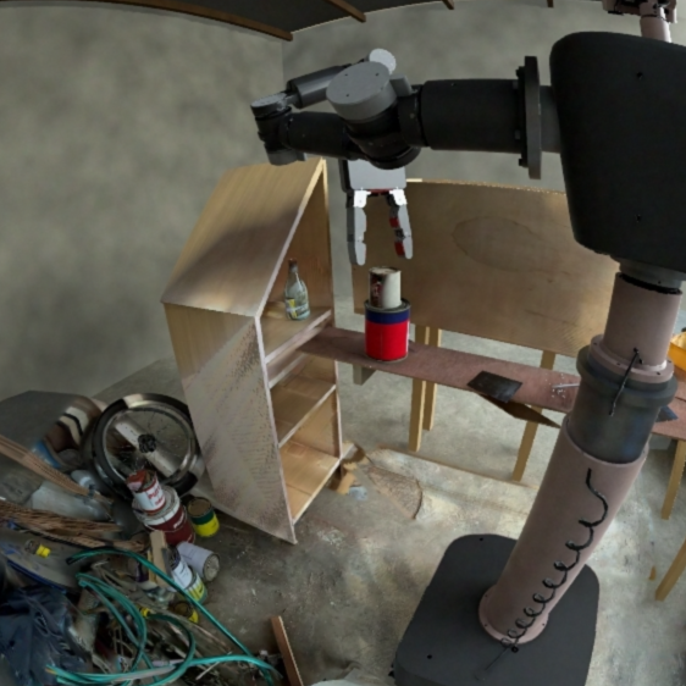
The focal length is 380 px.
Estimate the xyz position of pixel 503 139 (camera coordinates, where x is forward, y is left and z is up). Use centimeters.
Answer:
(39.7, -19.6, 24.9)

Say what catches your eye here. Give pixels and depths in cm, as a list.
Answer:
- white tin (183, 570): 93.5 cm
- wooden batten (275, 620): 95.6 cm
- small tin can (389, 288): 82.2 cm
- clear glass bottle (297, 286): 112.4 cm
- thin dark rectangular plate (482, 383): 77.5 cm

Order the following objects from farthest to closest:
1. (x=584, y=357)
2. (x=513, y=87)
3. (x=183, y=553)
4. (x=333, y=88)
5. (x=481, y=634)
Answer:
(x=183, y=553) → (x=481, y=634) → (x=584, y=357) → (x=333, y=88) → (x=513, y=87)

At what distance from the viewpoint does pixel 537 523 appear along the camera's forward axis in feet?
1.846

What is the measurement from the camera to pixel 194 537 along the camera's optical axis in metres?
1.268

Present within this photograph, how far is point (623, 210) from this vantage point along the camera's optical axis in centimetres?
31.5

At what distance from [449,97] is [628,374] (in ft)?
1.331

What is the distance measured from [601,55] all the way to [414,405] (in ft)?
4.821

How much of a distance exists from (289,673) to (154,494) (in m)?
0.712

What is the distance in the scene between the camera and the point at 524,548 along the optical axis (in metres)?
0.600

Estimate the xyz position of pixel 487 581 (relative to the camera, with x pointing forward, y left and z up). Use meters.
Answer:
(0.840, -0.394, -0.634)

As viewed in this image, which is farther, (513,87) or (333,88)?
(333,88)

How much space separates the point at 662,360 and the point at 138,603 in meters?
1.282

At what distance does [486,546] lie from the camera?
95.0 centimetres

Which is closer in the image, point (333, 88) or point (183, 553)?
point (333, 88)

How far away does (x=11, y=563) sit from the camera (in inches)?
21.15

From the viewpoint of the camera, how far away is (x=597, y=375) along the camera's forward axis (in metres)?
0.432

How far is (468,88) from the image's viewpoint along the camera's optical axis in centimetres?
38.3
